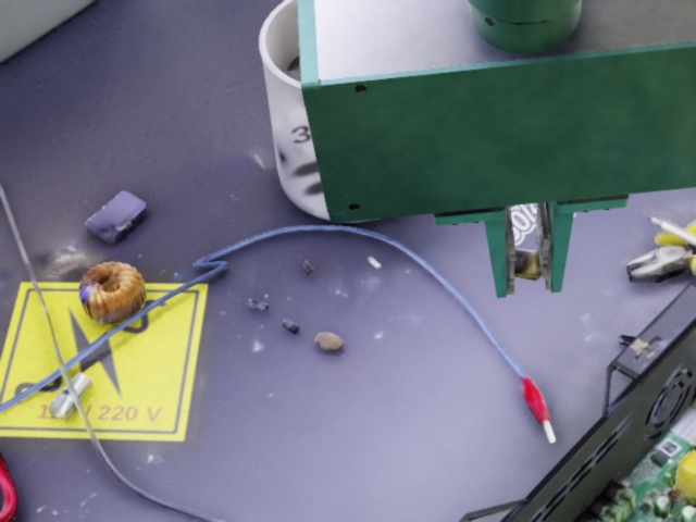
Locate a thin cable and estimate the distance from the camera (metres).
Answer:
(108, 464), 0.705 metres

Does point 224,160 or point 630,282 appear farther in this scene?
point 224,160

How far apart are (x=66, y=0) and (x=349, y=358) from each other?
0.314 meters

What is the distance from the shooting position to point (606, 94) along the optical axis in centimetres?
52.6

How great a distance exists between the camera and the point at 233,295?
0.779 metres

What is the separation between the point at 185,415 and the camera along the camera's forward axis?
2.394ft

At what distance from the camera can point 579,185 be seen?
57.5 centimetres

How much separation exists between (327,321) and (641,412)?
0.176 metres

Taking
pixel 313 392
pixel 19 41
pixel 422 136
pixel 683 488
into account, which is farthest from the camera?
pixel 19 41

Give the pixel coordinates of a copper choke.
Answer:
(114, 288)

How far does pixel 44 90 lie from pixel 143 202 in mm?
121

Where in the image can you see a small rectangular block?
[126,218]

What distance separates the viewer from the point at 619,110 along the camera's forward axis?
53.5 centimetres

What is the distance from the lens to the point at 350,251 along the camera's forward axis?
79.4 cm

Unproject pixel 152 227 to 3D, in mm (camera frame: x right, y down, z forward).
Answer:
(-100, -17, 815)

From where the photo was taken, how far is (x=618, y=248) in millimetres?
784

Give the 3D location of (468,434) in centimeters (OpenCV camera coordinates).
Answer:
(5.4, 7.8, 71.2)

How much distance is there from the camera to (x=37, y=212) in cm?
82.8

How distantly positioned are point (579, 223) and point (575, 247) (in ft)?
0.055

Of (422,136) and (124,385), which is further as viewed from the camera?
(124,385)
